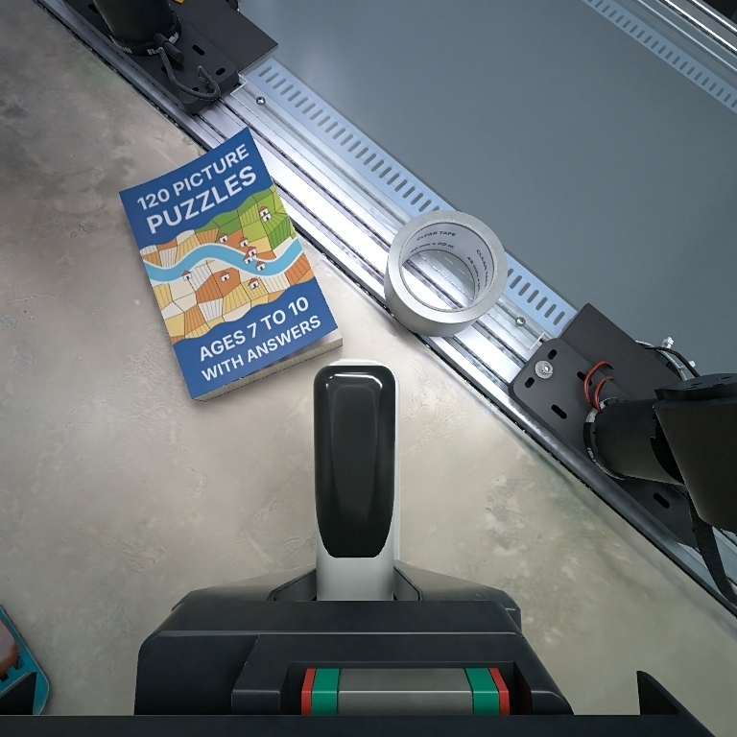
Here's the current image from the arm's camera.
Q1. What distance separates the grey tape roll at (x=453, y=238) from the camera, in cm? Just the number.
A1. 28.3

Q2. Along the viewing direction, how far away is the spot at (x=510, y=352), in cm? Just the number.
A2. 30.4

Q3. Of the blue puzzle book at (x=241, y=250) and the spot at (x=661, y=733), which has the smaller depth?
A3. spot at (x=661, y=733)

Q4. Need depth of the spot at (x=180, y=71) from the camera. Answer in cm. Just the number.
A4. 31.5

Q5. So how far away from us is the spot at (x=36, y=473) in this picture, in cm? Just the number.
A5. 24.6

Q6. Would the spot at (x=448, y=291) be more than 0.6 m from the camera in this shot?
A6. No

